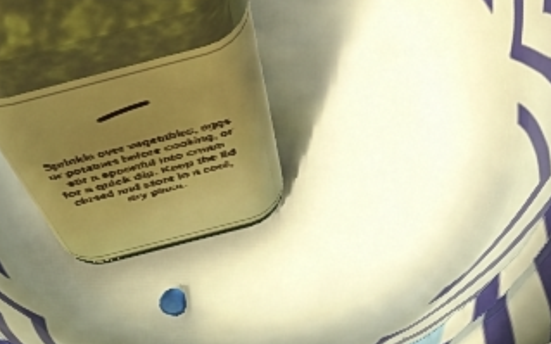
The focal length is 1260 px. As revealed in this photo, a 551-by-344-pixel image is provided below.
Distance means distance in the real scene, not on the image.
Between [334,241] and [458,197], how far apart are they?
0.024 m

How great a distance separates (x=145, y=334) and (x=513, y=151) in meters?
0.075

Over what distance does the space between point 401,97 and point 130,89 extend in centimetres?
8.1

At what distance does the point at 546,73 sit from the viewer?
22.6 cm

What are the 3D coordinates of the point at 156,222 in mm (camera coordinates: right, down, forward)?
(-21, 9, 222)

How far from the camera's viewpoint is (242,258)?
0.235 m

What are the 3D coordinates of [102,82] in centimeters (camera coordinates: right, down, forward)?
(-2.4, -1.3, 17.7)

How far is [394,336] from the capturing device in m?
0.216

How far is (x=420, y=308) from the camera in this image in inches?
8.75

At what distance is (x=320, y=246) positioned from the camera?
23.5 cm

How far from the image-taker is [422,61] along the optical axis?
0.820ft

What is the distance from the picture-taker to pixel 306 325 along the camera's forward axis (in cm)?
22.8

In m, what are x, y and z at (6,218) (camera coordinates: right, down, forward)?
(-0.052, 0.009, 0.241)

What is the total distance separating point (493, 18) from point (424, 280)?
0.179 ft

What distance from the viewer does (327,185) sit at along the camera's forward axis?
24.0 cm

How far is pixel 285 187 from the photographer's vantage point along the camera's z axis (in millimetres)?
241
